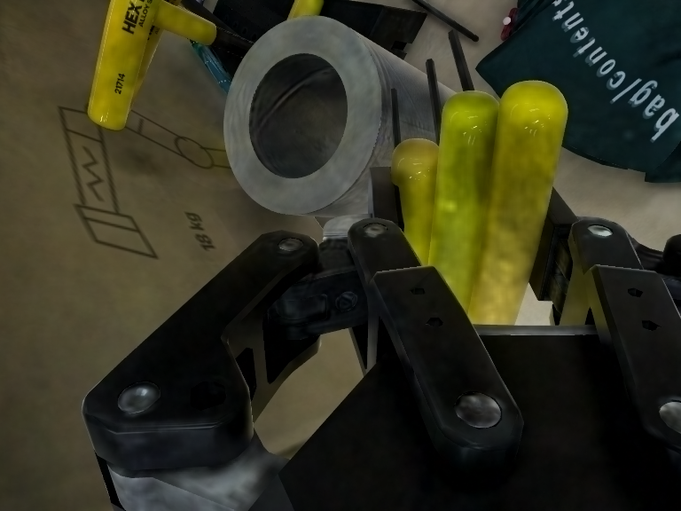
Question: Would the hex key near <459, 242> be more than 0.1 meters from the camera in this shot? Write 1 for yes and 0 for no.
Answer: 1

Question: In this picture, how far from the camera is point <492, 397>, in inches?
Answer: Approx. 2.9 inches.

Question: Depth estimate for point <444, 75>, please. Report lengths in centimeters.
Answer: Approx. 40.8 centimeters.

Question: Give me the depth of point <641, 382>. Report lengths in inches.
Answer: Approx. 3.0 inches.

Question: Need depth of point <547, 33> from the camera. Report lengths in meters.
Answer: Approx. 0.323 meters.

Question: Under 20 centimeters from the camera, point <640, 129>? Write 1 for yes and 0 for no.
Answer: 0

